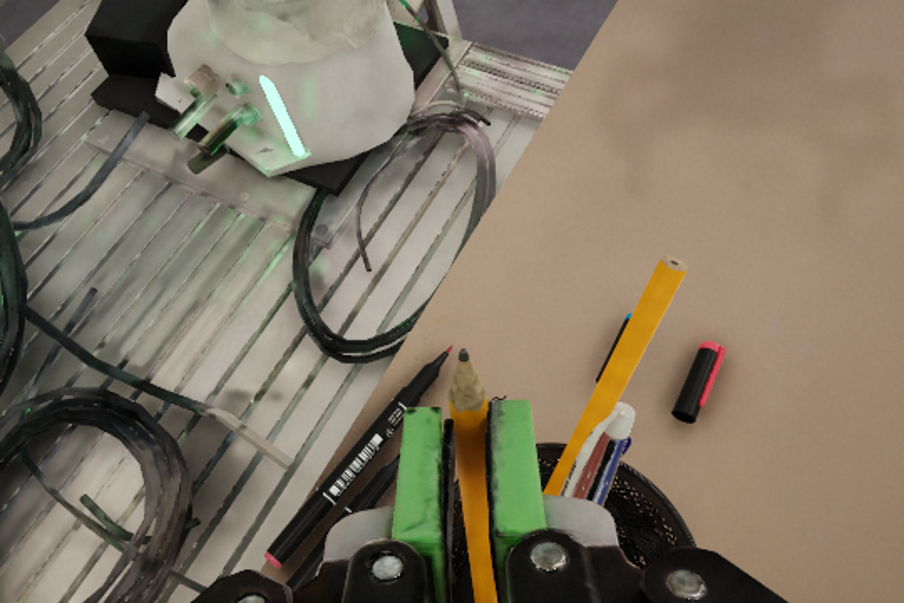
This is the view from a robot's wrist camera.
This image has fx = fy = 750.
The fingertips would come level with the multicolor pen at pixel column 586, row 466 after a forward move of 55 mm.
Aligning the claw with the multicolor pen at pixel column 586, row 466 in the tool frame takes 36 mm to the right and 48 mm down.
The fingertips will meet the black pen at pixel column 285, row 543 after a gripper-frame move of 72 mm to the left, 134 mm down and 109 mm forward.
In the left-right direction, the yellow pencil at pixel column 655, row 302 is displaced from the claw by 47 mm to the right.
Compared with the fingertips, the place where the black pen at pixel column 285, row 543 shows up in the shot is lower.
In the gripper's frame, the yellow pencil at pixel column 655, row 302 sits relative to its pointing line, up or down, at 10 mm up.
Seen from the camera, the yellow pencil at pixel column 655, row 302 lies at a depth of 191 mm.
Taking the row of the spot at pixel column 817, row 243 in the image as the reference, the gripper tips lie below it.
